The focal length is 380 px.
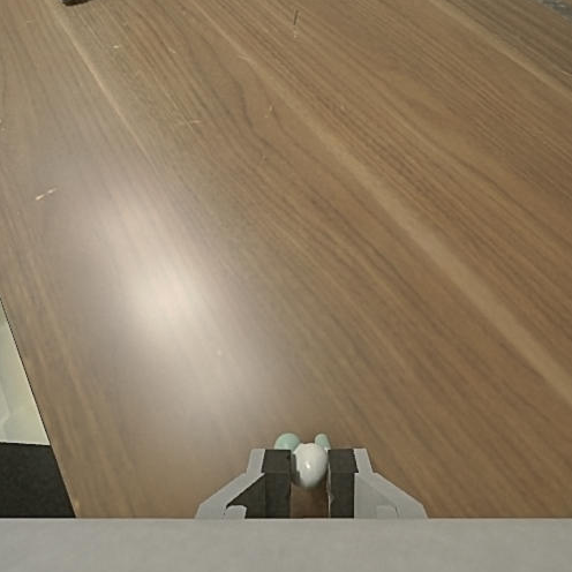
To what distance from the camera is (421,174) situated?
0.244 m

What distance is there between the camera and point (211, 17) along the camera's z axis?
1.051 ft

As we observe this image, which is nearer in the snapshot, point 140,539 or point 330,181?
point 140,539

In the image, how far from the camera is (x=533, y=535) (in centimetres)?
9.0

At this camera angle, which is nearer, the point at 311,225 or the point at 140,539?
the point at 140,539

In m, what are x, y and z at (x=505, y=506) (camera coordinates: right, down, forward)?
(0.096, 0.096, 0.169)

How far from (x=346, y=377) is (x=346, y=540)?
0.347 feet

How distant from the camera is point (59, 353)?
0.678 ft

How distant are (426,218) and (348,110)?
103 millimetres

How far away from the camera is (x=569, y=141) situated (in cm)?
25.0

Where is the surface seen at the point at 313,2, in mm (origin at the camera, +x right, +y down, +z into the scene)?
(25, -251, 325)

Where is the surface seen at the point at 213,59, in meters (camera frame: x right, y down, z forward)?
(-0.056, -0.181, 0.298)

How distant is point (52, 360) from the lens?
8.08 inches

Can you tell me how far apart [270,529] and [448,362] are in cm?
13.3

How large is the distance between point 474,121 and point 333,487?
25.4cm

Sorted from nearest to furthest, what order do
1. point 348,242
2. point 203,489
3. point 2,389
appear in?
point 203,489
point 348,242
point 2,389

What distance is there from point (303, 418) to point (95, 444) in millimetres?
98

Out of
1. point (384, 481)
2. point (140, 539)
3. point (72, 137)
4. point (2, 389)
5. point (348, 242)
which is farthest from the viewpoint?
point (2, 389)

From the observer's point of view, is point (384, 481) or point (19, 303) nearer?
point (384, 481)

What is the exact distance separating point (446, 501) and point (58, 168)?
29.3cm

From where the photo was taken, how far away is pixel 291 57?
29.6 cm

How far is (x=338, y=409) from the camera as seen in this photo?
0.618ft

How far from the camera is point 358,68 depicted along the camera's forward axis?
288mm
